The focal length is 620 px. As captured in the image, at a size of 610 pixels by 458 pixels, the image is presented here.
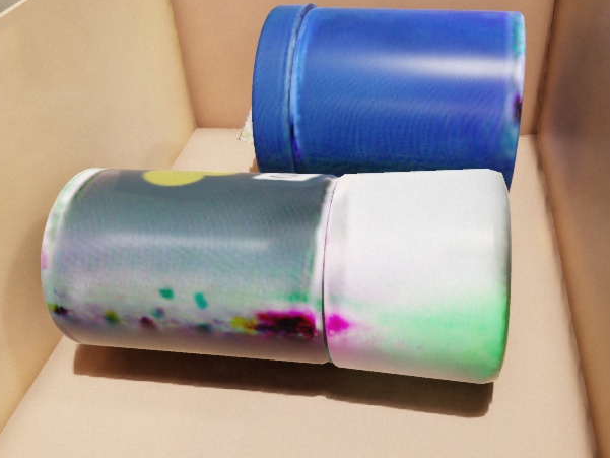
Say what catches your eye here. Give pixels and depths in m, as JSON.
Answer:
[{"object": "spray can", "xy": [138, 240], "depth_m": 0.195}]

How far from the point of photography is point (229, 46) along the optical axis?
0.339 meters

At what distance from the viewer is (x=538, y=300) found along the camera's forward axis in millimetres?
238

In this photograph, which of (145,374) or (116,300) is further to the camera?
(145,374)

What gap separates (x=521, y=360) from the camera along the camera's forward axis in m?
0.217

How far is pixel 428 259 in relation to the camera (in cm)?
17.3

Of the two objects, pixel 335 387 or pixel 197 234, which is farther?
pixel 335 387

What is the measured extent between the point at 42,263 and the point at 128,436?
0.064 m

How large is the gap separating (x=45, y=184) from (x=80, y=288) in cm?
5.5

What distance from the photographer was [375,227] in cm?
18.0

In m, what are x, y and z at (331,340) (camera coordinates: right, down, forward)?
(0.008, 0.034, 0.187)

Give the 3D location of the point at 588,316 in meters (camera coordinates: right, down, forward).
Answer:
(0.096, 0.030, 0.207)

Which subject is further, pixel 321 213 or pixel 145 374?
pixel 145 374

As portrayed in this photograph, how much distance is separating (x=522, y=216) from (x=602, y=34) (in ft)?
0.299

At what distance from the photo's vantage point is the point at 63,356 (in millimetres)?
241

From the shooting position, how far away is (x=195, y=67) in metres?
0.350

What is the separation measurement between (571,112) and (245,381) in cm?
16.9

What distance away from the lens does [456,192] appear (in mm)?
182
